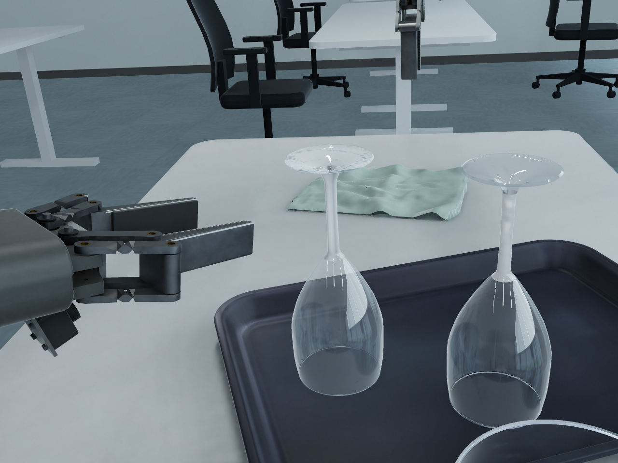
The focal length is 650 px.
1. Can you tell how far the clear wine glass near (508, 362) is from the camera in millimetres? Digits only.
463
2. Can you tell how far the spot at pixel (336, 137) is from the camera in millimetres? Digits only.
1255
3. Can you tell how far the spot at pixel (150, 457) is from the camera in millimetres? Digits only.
488
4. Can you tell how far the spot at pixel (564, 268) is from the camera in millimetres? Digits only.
707
